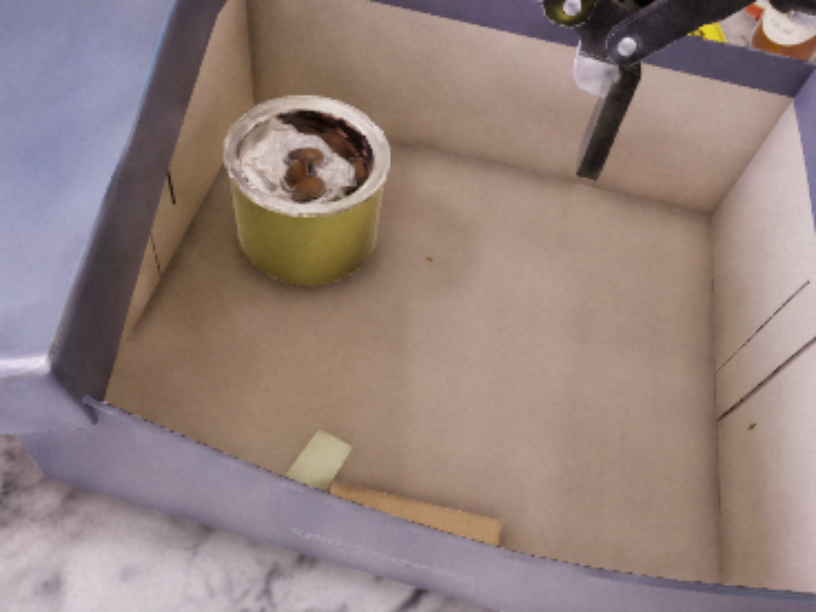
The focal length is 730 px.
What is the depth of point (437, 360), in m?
0.38
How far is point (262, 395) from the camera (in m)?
0.36
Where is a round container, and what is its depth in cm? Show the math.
Location: (264, 236)
Edges: (306, 95), (306, 283)
Span in pixels = 283 - 95 = 188 px
Real span ≈ 10.2 cm
Depth = focal length × real span / span in pixels = 730 × 10.2 / 188 = 39.6 cm
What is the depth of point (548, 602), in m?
0.27
